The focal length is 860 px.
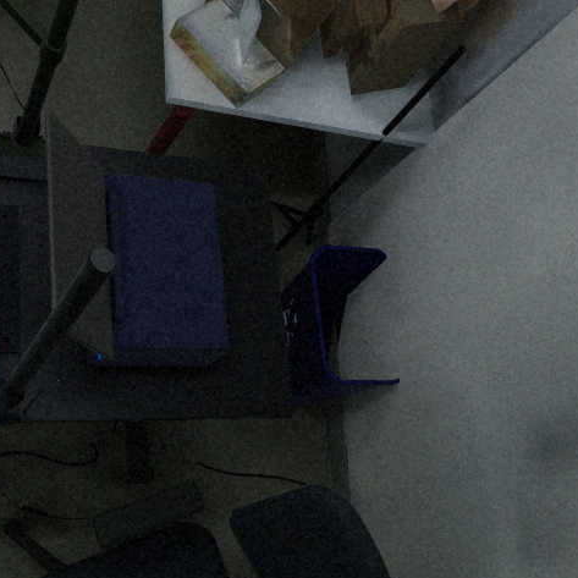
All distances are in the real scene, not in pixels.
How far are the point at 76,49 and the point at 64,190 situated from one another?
5.171ft

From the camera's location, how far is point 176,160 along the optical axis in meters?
1.943

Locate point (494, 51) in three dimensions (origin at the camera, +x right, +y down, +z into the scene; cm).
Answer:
(52.0, -59.7, 222.1)

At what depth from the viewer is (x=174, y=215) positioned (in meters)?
1.736

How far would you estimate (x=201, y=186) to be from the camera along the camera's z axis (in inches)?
70.29

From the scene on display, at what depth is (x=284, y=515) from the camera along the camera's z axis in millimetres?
1737

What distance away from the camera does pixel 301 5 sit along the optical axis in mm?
2152

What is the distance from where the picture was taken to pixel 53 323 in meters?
1.080

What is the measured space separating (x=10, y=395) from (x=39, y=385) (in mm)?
224

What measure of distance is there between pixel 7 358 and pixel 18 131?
463 mm

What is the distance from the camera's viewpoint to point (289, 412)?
72.29 inches

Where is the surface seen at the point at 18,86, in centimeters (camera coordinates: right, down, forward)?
(-84.5, -62.9, 275.3)

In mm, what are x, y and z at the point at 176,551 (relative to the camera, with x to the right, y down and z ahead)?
(-264, 616, 1986)

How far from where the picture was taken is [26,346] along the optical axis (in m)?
1.657

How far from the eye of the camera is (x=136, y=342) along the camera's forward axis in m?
1.610

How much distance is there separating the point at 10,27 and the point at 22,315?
4.869 ft

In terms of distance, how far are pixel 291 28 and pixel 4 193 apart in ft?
2.714

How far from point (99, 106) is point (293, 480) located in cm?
135.7
